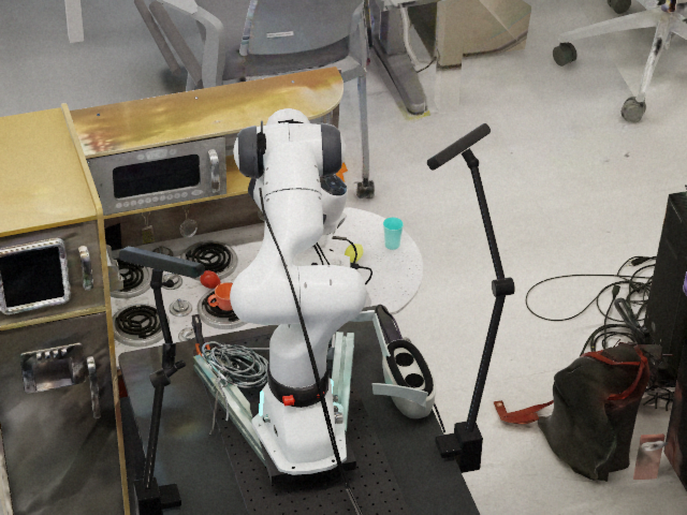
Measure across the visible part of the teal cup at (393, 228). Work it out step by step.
Physical size ≈ 7.9 cm
Opposite edges: (393, 216), (393, 249)
Apparent size = 249 - 216 = 33 px
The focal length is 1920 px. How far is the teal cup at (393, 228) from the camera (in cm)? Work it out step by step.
Distance = focal length * physical size / apparent size = 1920 * 7.9 / 33 = 459.6 cm
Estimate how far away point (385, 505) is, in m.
3.759
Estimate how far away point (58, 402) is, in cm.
426.7
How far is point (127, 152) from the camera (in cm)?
415.7
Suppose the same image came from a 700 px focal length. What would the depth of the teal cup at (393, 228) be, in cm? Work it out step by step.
Distance = focal length * physical size / apparent size = 700 * 7.9 / 33 = 167.6 cm
